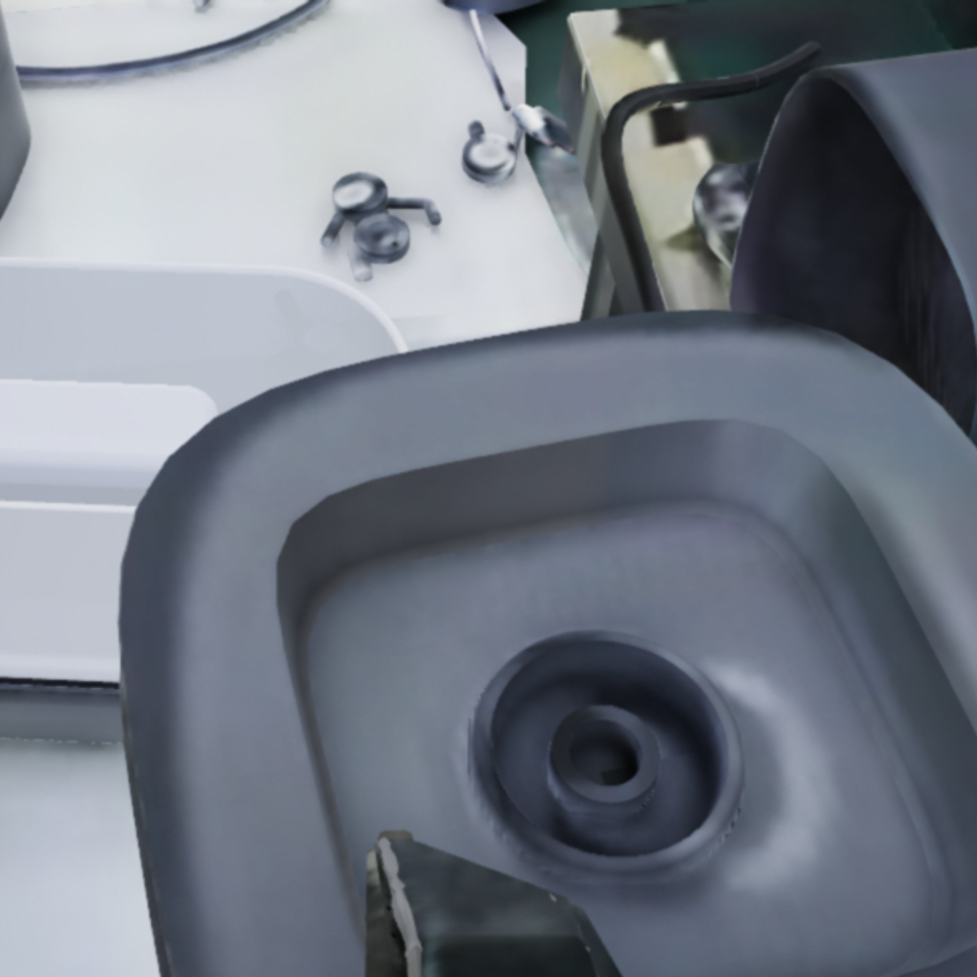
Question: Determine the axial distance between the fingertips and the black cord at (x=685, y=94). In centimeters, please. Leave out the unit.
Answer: 25.4

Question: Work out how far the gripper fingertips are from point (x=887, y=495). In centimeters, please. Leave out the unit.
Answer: 7.3

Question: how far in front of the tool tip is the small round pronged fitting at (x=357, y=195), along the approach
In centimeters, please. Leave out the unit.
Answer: 41.9

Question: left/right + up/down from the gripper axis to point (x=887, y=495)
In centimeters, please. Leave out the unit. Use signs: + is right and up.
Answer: [5.8, 1.0]

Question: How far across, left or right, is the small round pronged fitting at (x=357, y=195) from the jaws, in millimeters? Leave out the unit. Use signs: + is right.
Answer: 24

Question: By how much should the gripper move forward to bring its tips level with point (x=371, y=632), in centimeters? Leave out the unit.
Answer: 4.7

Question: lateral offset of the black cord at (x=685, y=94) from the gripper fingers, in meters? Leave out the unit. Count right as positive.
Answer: 0.089

